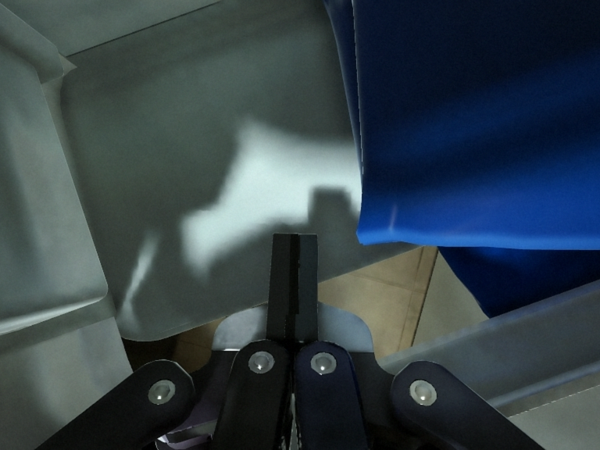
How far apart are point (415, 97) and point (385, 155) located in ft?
0.057

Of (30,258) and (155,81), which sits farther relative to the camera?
(155,81)

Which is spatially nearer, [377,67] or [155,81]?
[377,67]

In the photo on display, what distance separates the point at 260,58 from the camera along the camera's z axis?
169 mm

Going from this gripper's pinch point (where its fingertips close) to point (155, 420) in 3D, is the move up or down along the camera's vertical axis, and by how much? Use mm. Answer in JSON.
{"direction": "down", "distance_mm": 25}

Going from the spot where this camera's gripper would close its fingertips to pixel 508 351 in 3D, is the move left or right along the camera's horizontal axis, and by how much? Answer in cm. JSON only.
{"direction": "right", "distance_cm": 6.2}

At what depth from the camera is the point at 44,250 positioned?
0.085 m

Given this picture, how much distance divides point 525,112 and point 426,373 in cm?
6.7

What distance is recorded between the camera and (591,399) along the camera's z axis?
1.627ft

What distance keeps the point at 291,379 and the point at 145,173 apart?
0.104m

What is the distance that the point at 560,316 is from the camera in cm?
13.1

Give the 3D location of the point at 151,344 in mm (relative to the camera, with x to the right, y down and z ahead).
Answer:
(-487, 394, 1432)

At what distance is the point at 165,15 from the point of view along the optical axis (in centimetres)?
15.4

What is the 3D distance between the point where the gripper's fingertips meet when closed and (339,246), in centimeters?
3.7

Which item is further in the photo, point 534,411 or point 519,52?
point 534,411

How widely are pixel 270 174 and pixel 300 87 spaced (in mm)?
36

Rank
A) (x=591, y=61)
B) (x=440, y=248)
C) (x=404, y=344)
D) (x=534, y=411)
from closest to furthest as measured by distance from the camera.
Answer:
(x=591, y=61)
(x=440, y=248)
(x=534, y=411)
(x=404, y=344)

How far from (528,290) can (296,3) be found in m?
0.135

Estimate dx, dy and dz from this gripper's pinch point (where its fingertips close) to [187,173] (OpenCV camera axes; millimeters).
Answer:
(-42, -30, 38)

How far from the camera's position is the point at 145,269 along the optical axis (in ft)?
0.543

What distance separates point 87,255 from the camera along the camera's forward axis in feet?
0.327

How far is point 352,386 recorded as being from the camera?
0.082 m

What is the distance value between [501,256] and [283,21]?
11.9 cm

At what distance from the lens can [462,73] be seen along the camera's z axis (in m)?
0.110

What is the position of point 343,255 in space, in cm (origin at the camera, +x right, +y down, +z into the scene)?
(1.6, 1.2, 16.3)

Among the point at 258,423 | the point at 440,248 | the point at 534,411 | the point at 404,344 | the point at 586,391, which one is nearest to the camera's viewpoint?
the point at 258,423

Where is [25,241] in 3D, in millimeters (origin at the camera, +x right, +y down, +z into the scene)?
(-50, 3, 80)
